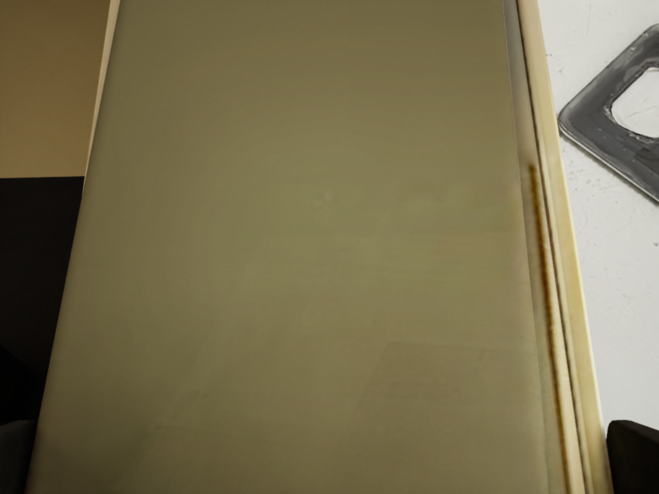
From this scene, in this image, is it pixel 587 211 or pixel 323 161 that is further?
pixel 587 211

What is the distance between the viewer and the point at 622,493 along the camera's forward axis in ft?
0.335

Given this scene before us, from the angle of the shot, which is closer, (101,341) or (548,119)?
(101,341)

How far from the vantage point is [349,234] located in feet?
0.375

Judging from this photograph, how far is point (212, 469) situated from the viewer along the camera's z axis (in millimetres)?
100

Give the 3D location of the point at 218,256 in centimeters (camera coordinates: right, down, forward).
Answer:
(-1.7, 0.1, 11.3)

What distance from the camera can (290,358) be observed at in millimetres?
106

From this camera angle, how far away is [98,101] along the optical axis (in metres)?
0.134

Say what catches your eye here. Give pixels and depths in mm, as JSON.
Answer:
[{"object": "gray phone back cover", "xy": [603, 134], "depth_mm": 297}]

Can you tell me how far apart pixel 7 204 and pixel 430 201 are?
2.674 feet

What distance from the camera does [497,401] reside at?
10.2 centimetres

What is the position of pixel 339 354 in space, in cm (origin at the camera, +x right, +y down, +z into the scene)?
(0.1, 1.5, 10.6)

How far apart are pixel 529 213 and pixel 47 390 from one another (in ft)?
0.255

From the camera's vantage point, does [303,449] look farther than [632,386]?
No

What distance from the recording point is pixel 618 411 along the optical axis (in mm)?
249

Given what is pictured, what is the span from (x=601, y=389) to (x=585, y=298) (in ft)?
0.109

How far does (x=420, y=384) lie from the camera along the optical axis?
0.104m
